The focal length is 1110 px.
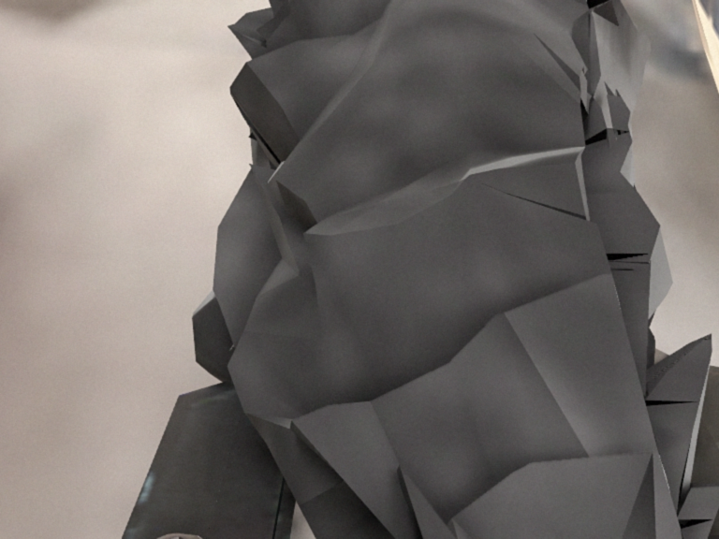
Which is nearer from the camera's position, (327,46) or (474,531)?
(474,531)

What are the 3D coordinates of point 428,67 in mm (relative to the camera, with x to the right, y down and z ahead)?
(6, -17, 94)

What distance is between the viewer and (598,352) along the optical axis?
0.073 m

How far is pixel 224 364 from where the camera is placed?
0.355 ft

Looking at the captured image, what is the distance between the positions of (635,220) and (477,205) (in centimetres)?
1.6

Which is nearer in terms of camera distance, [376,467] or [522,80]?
[376,467]

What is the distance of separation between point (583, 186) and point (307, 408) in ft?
0.092

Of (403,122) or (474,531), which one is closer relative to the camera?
(474,531)

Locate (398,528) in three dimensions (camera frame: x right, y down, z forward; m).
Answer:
(0.002, 0.016, 0.070)

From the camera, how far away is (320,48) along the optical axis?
0.103 m

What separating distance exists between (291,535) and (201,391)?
2.6cm

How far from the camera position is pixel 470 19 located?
0.096m

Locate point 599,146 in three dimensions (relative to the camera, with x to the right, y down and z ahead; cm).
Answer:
(2.1, -1.1, 9.6)

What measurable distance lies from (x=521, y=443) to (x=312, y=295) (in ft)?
0.073

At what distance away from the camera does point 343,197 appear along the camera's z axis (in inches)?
3.45

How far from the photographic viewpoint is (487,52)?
9.4 centimetres

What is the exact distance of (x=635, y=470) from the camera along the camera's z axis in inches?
2.72

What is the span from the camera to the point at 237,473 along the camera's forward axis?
0.292 feet

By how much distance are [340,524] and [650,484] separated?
22 mm

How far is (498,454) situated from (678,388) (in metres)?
0.016

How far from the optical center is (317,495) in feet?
0.254
